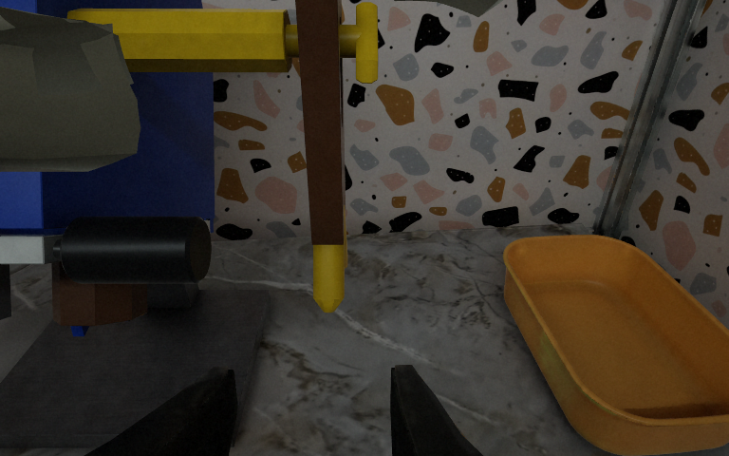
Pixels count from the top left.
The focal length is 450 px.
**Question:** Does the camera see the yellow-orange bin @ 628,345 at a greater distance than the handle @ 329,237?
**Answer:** yes

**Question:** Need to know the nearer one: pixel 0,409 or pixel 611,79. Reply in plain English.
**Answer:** Out of pixel 0,409 and pixel 611,79, closest to the camera is pixel 0,409.

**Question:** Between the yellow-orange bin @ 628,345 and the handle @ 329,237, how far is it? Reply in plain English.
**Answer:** A straight line from the handle @ 329,237 to the yellow-orange bin @ 628,345 would be 43.4cm long.

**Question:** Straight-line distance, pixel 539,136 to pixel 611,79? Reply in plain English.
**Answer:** As the crow flies, pixel 539,136 to pixel 611,79 is 11.2cm.

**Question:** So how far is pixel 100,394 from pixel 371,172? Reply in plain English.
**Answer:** Pixel 371,172 lies at a distance from pixel 100,394 of about 40.5cm.

